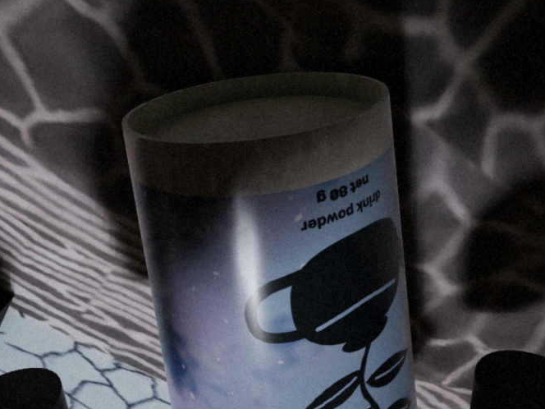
Need the closer of the surface at column 445, row 11 and the surface at column 112, row 80 to the camera. surface at column 445, row 11
Is the surface at column 84, row 223 more distant from the camera than 30 centimetres? Write 1 for yes and 0 for no. 0
I want to know how far the surface at column 535, row 204 is from the surface at column 445, row 11. Use centimetres. Digits only. 6.4
Find the distance between the surface at column 229, row 280 and the camera. Use centimetres. Digits only. 7.3
